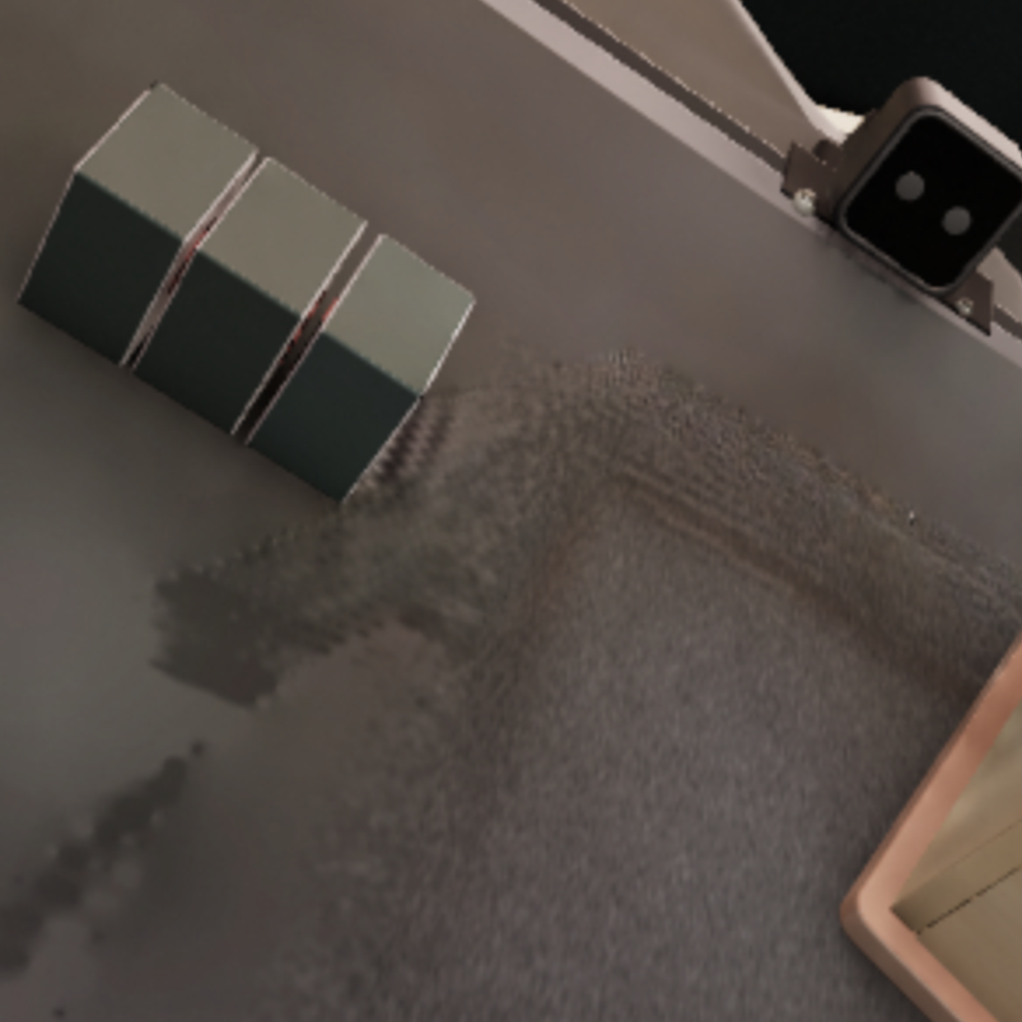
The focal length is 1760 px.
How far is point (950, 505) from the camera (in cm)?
49.0
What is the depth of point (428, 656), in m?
0.353
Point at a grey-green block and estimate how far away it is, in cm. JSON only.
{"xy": [183, 355], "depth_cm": 34.0}
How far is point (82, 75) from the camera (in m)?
0.383
